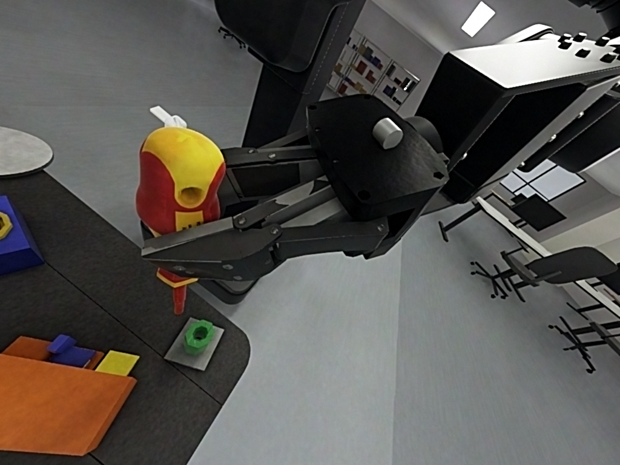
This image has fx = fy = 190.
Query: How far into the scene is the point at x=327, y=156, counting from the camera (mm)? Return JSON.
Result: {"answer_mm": 84}
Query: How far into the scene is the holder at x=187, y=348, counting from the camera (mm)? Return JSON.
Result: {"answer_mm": 233}
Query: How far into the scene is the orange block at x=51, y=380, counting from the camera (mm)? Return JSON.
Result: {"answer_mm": 173}
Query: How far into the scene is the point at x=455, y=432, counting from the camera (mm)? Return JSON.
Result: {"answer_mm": 1129}
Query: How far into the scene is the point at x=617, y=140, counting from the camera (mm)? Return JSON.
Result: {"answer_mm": 123}
